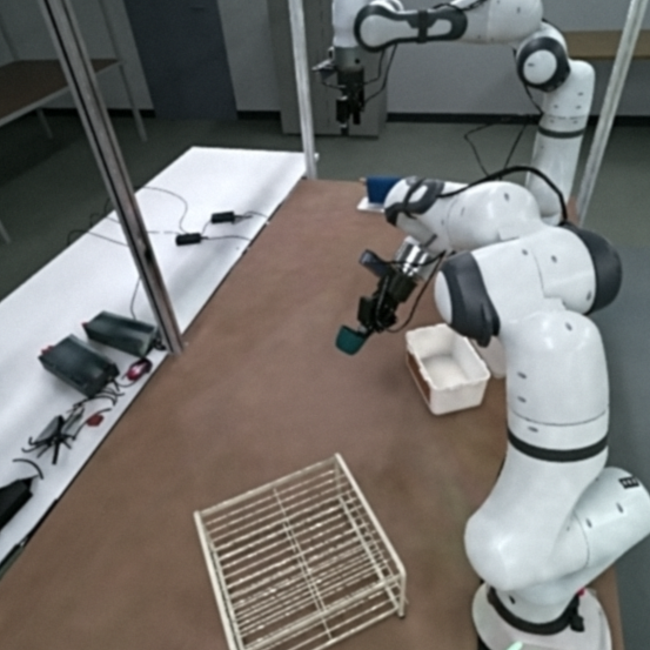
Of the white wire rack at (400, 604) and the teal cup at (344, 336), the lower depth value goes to the white wire rack.
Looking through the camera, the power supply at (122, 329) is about 1.5 metres away.
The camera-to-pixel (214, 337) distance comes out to 1.6 metres.
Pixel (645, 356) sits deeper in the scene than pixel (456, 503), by 1.3 metres.
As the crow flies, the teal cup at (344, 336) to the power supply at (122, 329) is 0.8 metres.
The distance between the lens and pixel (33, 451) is 1.3 metres.
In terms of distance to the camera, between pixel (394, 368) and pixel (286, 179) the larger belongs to pixel (286, 179).
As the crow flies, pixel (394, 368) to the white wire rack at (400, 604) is 0.6 metres.
